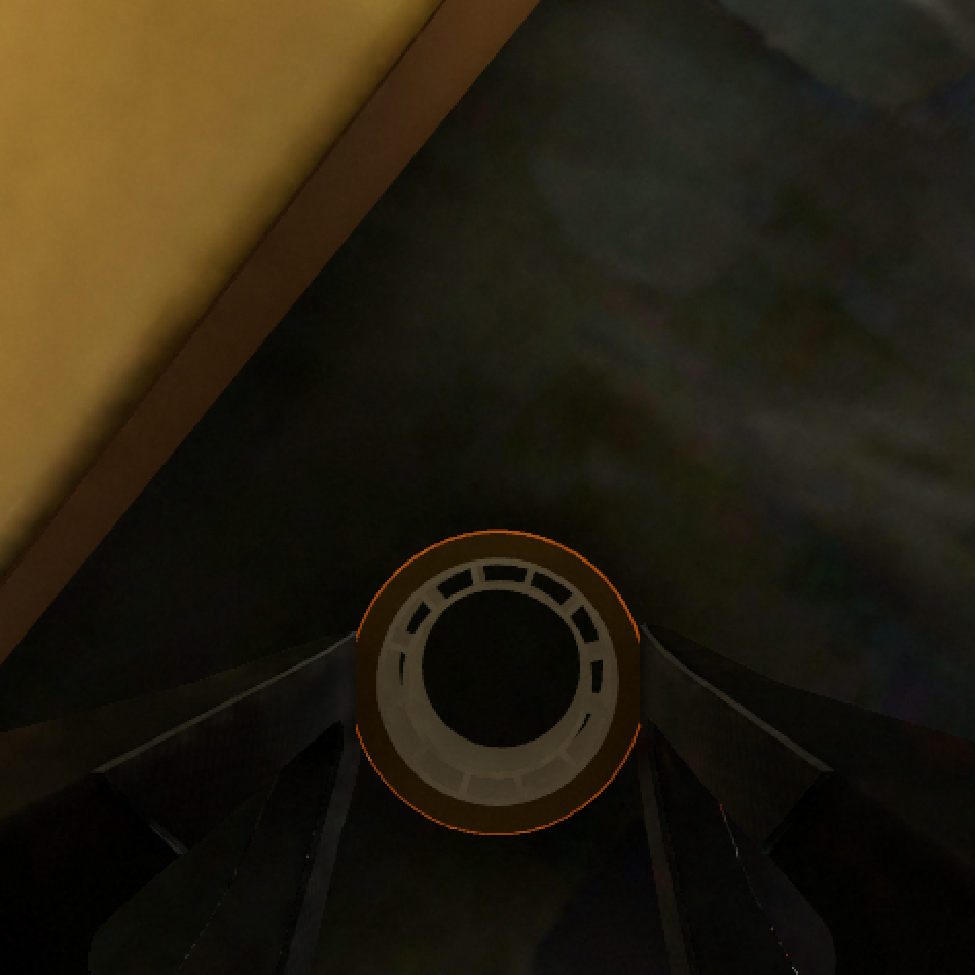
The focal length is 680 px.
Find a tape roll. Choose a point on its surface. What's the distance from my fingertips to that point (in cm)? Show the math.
Where the fingertips would meet: at (499, 665), depth ≈ 10.3 cm
Tape roll: at (556, 790), depth ≈ 9.5 cm
Forward = object depth − fingertip depth = 9.5 − 10.3 = -0.8 cm
Right of the fingertips ≈ 0.8 cm
Down from the fingertips ≈ 1.5 cm
Distance = √(forward² + right² + down²) = √((-0.8)² + 0.8² + 1.5²) = 1.9 cm
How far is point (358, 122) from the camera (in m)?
0.099
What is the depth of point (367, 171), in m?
0.111
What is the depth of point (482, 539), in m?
0.099
